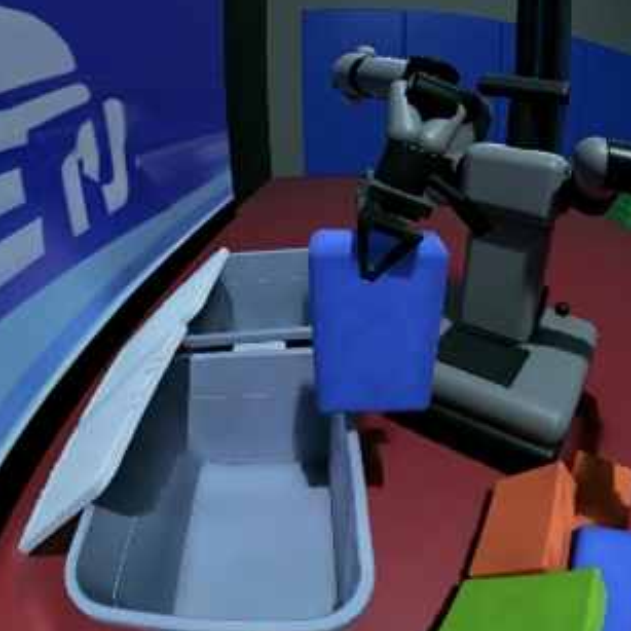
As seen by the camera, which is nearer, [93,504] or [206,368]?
[93,504]

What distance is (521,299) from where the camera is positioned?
2.438 feet

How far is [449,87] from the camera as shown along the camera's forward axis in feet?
1.160

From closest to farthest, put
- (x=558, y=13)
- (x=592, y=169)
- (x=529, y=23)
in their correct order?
(x=592, y=169) < (x=558, y=13) < (x=529, y=23)

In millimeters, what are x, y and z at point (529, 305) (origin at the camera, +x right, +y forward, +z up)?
(432, 739, 27)

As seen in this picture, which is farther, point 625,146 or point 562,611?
point 625,146

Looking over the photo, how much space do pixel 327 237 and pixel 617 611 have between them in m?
0.679

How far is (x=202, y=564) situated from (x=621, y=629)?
71.9cm

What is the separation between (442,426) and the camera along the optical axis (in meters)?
0.801

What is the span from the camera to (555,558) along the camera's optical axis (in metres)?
0.443

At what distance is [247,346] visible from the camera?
804 millimetres

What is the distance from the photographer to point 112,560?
0.437 metres

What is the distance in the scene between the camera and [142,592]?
47.1 centimetres

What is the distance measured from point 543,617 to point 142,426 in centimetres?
66.7

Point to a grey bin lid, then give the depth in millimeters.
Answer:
(58, 514), 472 millimeters

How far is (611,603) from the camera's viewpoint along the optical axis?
370 mm

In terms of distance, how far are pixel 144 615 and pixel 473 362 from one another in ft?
2.362

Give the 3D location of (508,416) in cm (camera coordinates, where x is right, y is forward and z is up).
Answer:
(36.3, 68.3, -18.8)

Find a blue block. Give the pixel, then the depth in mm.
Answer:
(360, 364), 469 mm
